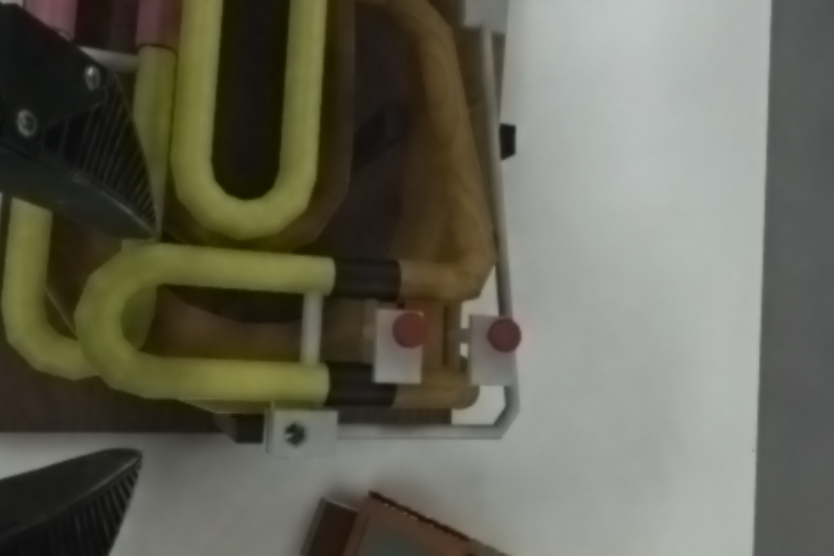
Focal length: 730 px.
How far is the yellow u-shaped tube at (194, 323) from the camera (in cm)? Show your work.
Real size ≈ 7.2 cm
Endpoints: (74, 313), (321, 335)
Size in the image = √((321 - 74)² + (335 - 313)²) = 248 px
Depth = focal length × real size / size in the image = 730 × 7.2 / 248 = 21.2 cm
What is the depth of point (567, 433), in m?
0.428
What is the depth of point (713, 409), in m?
0.465
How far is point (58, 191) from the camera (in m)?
0.158
